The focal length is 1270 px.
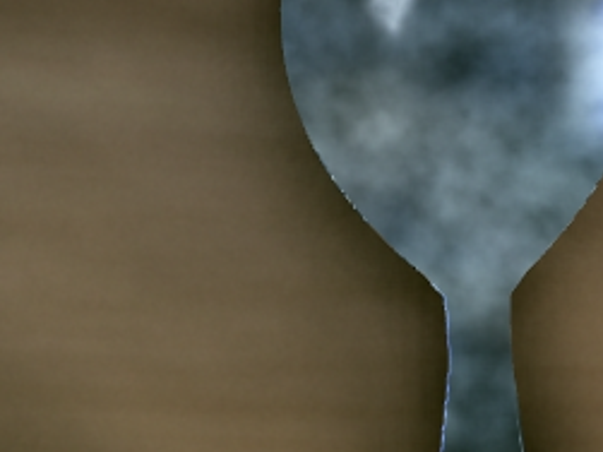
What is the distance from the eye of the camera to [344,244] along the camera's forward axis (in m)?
0.152

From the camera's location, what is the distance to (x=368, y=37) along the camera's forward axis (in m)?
0.147

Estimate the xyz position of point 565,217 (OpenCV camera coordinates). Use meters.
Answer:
(0.030, -0.001, 0.144)

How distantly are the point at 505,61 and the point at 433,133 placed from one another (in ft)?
0.039

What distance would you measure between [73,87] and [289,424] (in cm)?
4.8

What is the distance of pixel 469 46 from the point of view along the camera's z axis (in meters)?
0.150

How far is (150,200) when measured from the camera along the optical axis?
15.0cm

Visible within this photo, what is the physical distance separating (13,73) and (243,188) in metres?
0.030

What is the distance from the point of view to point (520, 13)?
14.8cm

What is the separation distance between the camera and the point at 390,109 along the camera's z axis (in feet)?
0.489

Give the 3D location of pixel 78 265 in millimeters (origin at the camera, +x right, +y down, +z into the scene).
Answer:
(-27, 5, 150)

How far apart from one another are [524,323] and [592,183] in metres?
0.020

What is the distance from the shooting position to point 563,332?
0.155 meters

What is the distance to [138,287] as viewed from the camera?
15.1 centimetres
